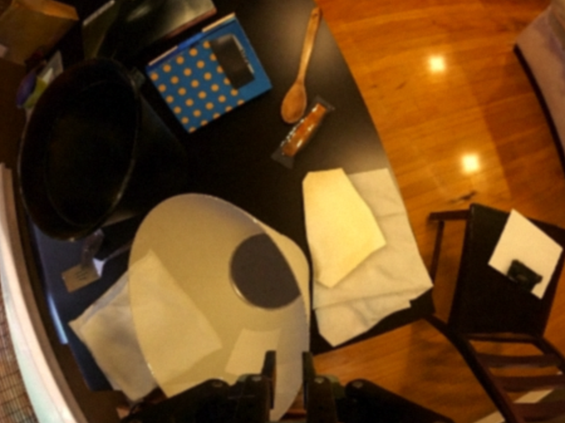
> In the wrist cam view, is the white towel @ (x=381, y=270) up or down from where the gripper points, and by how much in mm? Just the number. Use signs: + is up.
+4
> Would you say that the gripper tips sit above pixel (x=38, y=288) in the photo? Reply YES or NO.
NO
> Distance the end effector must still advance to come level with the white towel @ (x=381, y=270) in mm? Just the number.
372
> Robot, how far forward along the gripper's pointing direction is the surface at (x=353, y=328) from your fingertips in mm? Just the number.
389
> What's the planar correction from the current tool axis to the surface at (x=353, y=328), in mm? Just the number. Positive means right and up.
+122, -115
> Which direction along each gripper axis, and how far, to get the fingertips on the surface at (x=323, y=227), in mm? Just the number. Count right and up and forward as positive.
+57, +86, +367
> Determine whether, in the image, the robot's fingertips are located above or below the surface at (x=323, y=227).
below
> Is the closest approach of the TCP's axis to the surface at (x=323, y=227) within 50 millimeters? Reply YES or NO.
NO
